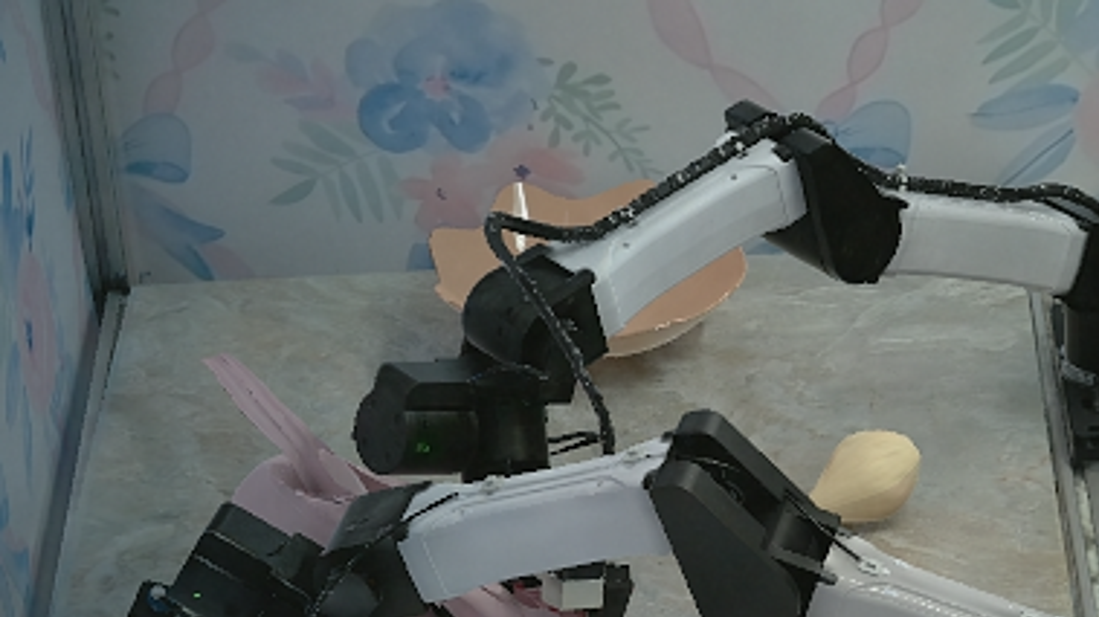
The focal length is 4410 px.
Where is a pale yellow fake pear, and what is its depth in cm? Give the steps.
Position in the image: (874, 467)
Endpoints: (832, 455), (908, 498)
Size in the image = √((908 - 832)² + (498 - 455)²) = 87 px
Actual size ≈ 6.2 cm
Distance from the camera = focal length · actual size / size in the image = 4410 · 6.2 / 87 = 314.3 cm
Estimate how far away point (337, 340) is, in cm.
340.3
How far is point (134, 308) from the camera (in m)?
3.46
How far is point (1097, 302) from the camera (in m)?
3.20
